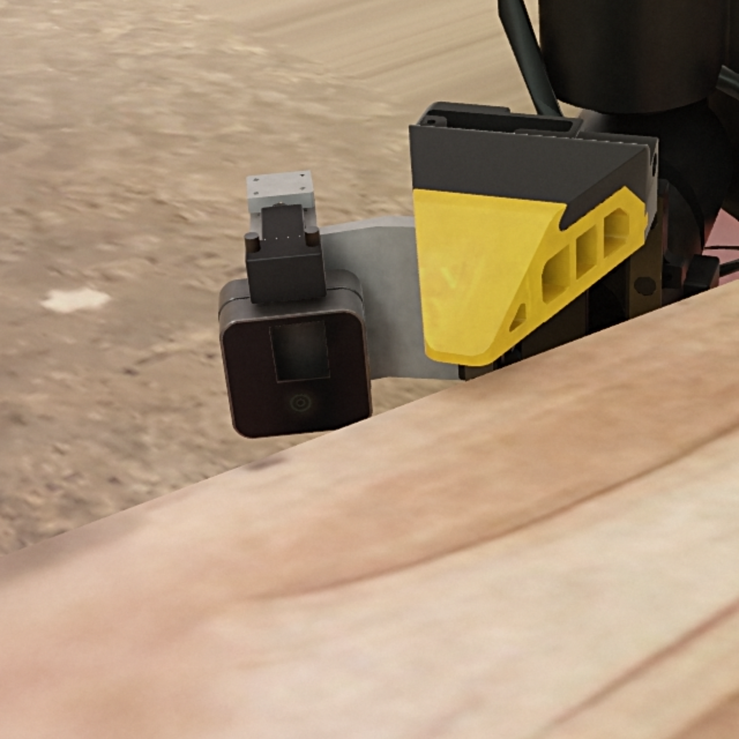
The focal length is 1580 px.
The surface at x=388, y=595 has a depth from the camera of 297 mm.
In camera coordinates, the surface at x=606, y=112 has a depth of 480 mm.
The difference in camera distance, the surface at x=344, y=273 minus the surface at x=620, y=549, is 150 mm.
The Euclidean distance from the surface at x=599, y=239 to the surface at x=692, y=577 measures 95 mm.
Relative to the camera, the surface at x=692, y=577 sits at a depth of 299 mm.
Ranking the surface at x=599, y=239 and the surface at x=310, y=530 by depth, the farther comes out as the surface at x=599, y=239.
